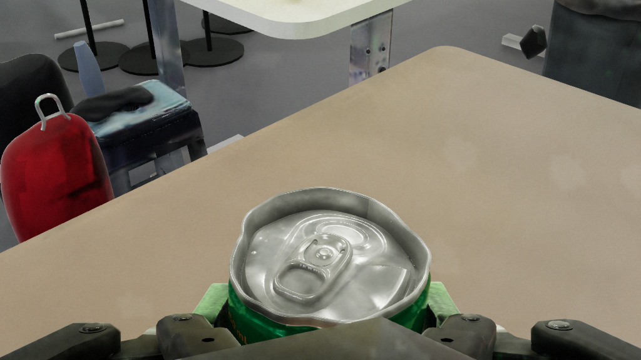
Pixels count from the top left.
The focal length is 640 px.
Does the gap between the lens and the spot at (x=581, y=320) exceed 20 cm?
Yes

